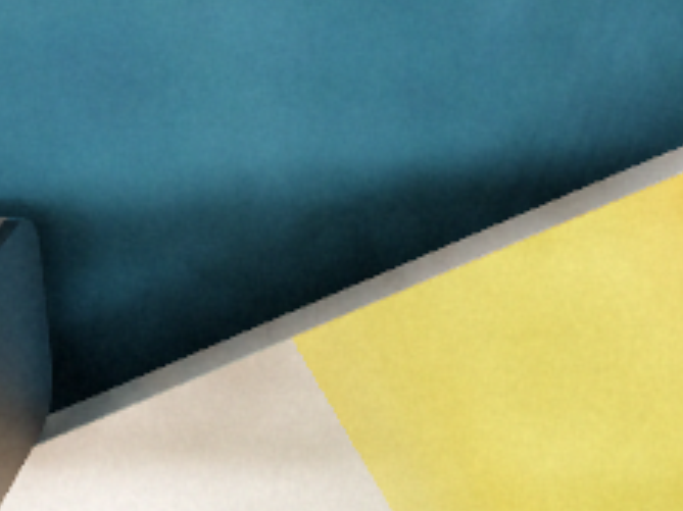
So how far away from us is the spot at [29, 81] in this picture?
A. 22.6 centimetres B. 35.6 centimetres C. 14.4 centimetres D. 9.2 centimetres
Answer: C.
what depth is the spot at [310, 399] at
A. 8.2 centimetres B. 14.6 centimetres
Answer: B.
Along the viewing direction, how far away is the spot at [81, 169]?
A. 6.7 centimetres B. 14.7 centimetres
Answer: B.
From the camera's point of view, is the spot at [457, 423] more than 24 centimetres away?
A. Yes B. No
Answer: B.
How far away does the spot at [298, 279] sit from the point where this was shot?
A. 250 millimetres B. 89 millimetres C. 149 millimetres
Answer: C.
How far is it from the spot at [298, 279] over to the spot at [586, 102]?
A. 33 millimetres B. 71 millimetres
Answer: A.
